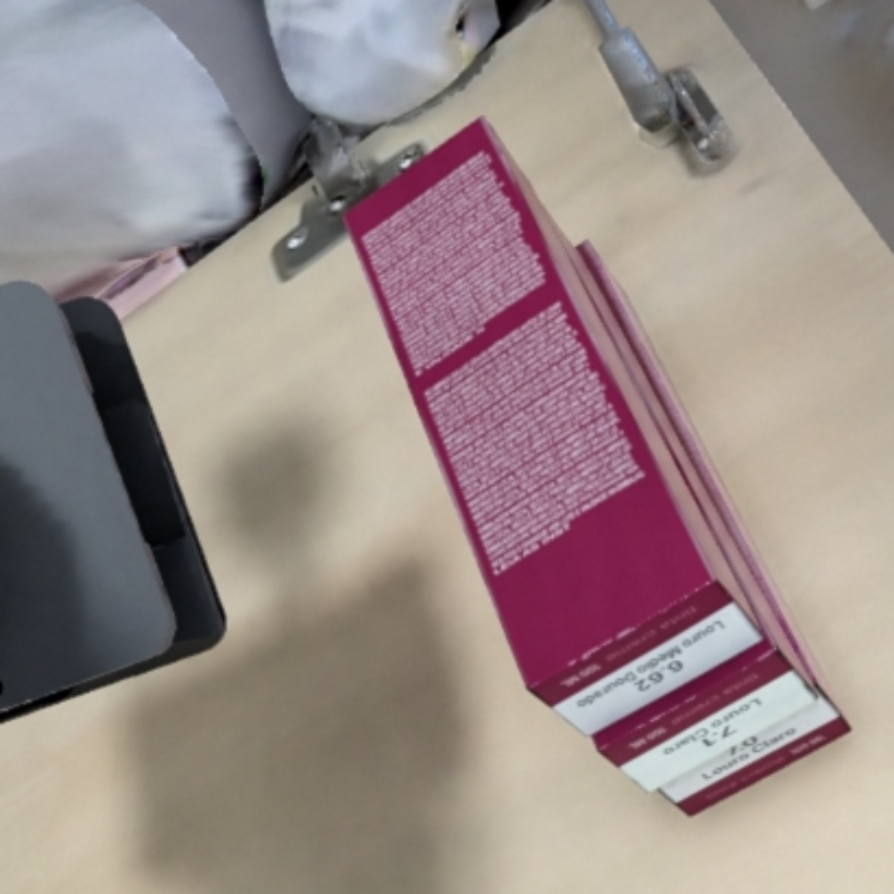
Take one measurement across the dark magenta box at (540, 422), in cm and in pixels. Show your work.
Physical size ≈ 5.2 cm
Edge pixels: (442, 474), (629, 377)
Size in the image = √((629 − 442)² + (474 − 377)²) = 211 px
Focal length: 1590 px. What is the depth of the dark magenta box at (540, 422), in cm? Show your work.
Distance = focal length × physical size ÷ size in the image = 1590 × 5.2 ÷ 211 = 39.2 cm
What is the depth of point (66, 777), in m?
0.54
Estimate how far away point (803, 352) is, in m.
0.46
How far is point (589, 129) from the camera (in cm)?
53.8
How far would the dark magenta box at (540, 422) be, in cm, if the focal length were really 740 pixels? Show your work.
Distance = focal length × physical size ÷ size in the image = 740 × 5.2 ÷ 211 = 18.2 cm
